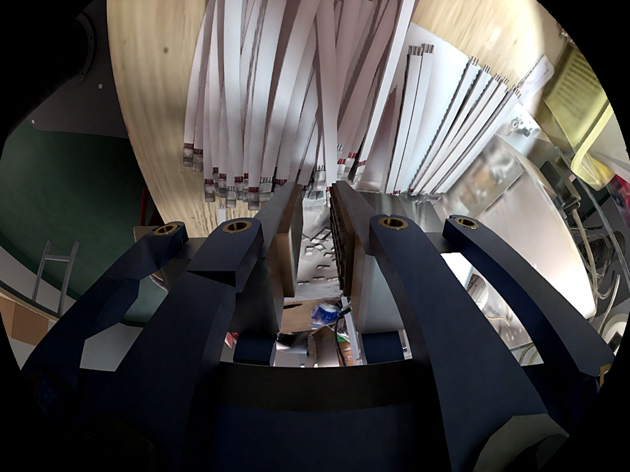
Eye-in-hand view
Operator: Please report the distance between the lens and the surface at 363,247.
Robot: 4.3 cm
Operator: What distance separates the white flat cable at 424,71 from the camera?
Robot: 7.8 cm
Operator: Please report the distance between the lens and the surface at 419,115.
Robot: 10.1 cm
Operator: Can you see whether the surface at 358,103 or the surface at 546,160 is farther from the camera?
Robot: the surface at 546,160
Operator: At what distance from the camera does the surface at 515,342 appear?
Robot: 9.0 cm
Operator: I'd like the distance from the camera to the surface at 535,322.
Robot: 1.7 cm
